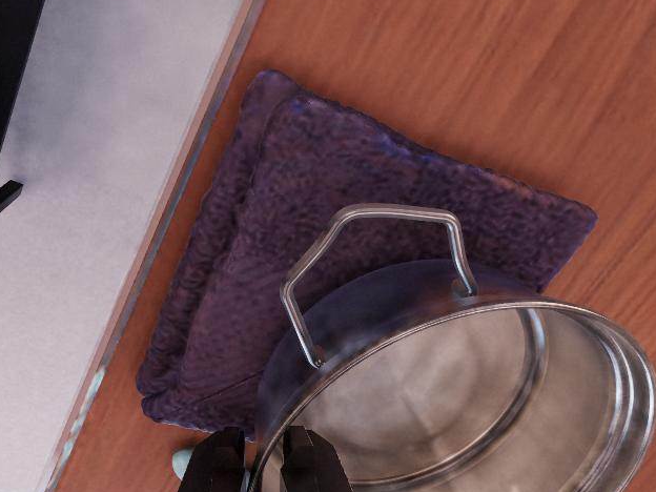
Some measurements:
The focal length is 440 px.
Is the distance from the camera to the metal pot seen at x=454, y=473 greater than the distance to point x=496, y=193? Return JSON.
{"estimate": true}

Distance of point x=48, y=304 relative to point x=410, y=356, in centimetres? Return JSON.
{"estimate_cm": 95.5}

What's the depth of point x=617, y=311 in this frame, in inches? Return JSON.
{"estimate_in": 7.0}

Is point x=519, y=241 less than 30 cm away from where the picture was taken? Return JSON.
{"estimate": true}

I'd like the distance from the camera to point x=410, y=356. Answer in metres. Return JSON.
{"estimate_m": 0.133}

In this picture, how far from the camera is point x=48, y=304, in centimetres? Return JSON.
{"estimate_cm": 85.9}

